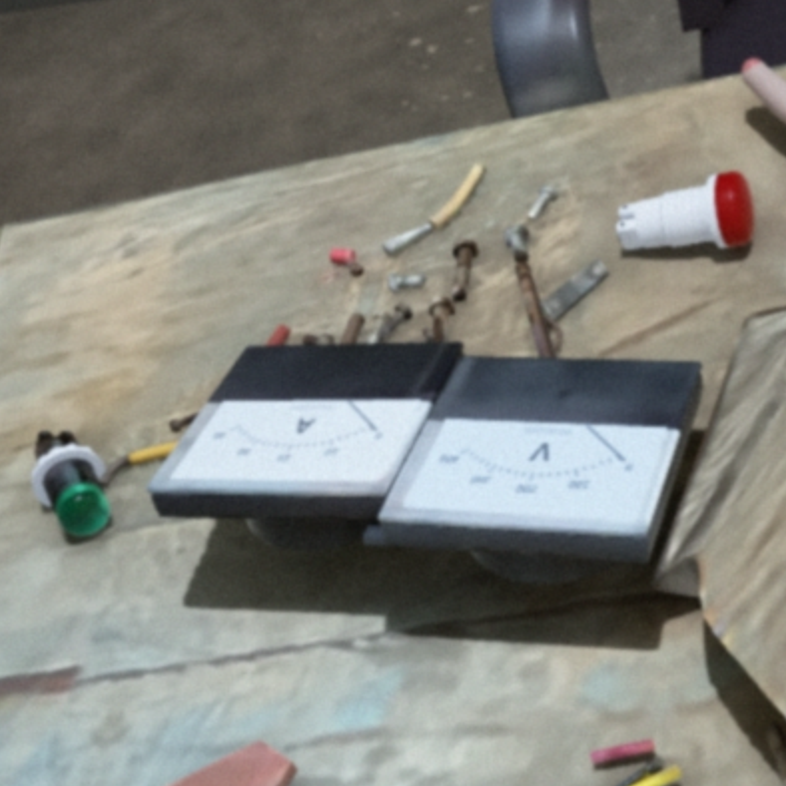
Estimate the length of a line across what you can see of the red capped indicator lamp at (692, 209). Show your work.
Physical size ≈ 5.2 cm
Edge pixels: (618, 211), (753, 208)
Size in the image = √((753 − 618)² + (211 − 208)²) = 135 px
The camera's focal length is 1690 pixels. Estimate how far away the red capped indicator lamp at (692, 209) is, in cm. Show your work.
Distance = focal length × physical size ÷ size in the image = 1690 × 5.2 ÷ 135 = 65.1 cm
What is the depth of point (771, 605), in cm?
49.1
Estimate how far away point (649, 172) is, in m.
0.673
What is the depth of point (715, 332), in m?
0.614
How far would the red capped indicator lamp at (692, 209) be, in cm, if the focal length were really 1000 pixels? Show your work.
Distance = focal length × physical size ÷ size in the image = 1000 × 5.2 ÷ 135 = 38.5 cm
